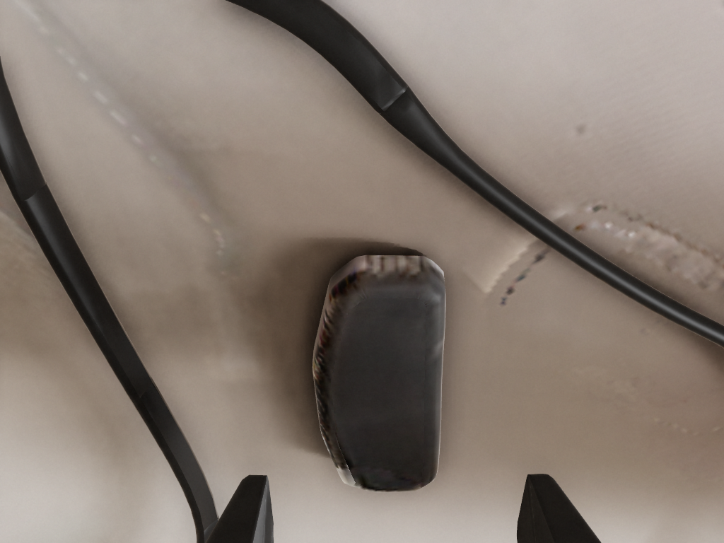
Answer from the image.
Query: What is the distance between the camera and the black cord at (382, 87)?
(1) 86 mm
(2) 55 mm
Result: 1
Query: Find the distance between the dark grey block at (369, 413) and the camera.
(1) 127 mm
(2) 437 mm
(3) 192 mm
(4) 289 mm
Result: 1
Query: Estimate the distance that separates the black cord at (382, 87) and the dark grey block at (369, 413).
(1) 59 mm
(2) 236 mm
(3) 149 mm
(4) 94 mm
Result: 1
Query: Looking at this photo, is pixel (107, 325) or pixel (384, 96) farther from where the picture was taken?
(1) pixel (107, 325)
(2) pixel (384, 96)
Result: 1
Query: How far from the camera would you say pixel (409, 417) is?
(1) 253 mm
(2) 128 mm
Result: 2
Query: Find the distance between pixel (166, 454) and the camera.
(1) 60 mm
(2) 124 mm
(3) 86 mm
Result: 2
